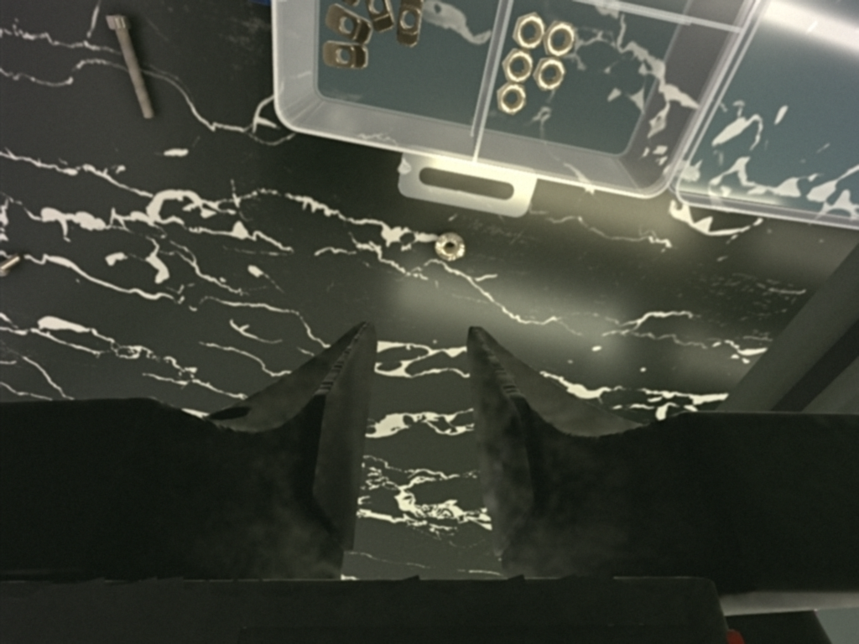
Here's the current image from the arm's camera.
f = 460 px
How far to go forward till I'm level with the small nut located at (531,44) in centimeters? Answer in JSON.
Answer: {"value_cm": 8.6}
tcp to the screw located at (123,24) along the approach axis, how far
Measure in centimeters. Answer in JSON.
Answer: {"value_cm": 9.7}
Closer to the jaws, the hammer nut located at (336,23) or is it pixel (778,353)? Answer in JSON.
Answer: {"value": "hammer nut located at (336,23)"}
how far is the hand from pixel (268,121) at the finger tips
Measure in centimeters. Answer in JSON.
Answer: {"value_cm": 10.9}
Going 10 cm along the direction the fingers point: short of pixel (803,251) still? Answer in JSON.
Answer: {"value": false}
